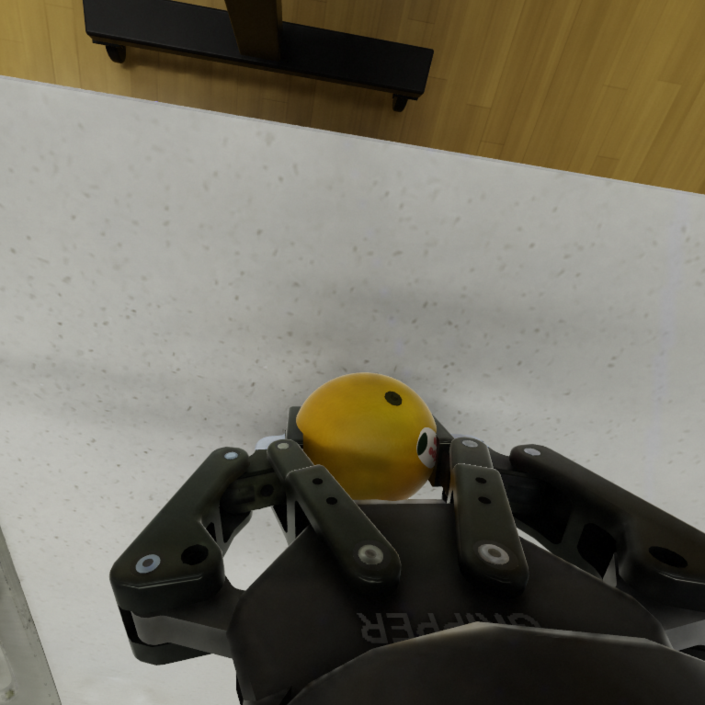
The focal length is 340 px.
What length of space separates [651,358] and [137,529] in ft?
1.059

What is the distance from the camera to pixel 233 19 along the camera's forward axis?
61.7cm

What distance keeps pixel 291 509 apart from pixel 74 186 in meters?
0.160

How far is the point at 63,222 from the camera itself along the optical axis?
0.449ft

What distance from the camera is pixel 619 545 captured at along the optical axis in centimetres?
9.3

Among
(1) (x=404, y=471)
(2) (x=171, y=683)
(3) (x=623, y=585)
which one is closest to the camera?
(3) (x=623, y=585)

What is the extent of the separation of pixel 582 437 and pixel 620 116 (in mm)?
1087

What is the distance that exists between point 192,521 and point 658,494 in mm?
298

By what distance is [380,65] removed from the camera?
0.803 metres

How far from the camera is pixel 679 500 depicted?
26.0cm

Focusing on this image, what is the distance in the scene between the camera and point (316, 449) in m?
0.125

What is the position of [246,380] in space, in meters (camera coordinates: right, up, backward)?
(-0.063, -0.020, -0.176)

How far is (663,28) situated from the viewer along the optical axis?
3.294 ft

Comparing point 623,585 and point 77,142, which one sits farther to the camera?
point 77,142

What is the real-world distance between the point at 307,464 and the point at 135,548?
2.13 inches

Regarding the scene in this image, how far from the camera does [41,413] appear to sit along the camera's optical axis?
157 millimetres

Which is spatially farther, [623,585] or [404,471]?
[404,471]

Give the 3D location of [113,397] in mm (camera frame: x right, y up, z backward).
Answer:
(-137, -29, -163)

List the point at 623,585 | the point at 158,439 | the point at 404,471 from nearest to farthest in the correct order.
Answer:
1. the point at 623,585
2. the point at 404,471
3. the point at 158,439

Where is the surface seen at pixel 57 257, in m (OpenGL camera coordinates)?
(-0.140, 0.040, -0.140)

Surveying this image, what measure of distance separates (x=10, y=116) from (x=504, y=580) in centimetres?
22.2

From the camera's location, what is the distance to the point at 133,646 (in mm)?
59
